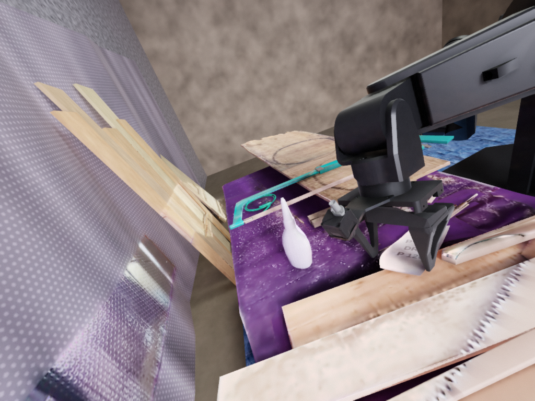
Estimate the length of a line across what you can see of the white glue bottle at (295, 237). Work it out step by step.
Actual span ≈ 4.0 cm
Opposite edges: (282, 242), (305, 234)
Apparent span = √((305 - 282)² + (242 - 234)²) = 24 px
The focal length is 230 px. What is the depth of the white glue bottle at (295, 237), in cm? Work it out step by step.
Depth = focal length · actual span / apparent span = 230 · 4.0 / 24 = 38.3 cm
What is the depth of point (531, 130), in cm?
64.4
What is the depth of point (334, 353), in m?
0.231
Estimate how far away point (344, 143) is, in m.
0.269
